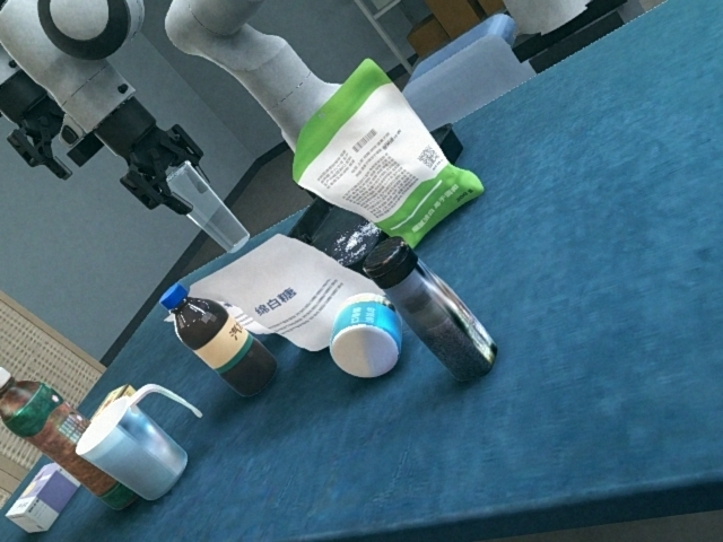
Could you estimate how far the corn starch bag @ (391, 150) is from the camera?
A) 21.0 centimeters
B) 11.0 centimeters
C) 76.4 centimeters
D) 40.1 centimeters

C) 76.4 centimeters

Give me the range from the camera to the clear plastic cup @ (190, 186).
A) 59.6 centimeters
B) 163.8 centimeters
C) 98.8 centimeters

C) 98.8 centimeters

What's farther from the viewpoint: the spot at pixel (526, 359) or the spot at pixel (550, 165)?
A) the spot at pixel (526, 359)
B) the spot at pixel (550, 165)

B) the spot at pixel (550, 165)

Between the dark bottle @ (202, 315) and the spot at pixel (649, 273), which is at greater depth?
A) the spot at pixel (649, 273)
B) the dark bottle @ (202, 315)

B) the dark bottle @ (202, 315)

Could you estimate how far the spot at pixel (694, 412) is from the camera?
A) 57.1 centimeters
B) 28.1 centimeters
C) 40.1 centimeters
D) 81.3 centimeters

C) 40.1 centimeters

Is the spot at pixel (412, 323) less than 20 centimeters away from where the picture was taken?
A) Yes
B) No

B) No

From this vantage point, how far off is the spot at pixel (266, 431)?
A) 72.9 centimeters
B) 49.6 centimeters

A) 72.9 centimeters

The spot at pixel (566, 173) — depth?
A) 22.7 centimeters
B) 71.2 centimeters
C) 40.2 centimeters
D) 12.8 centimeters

B) 71.2 centimeters

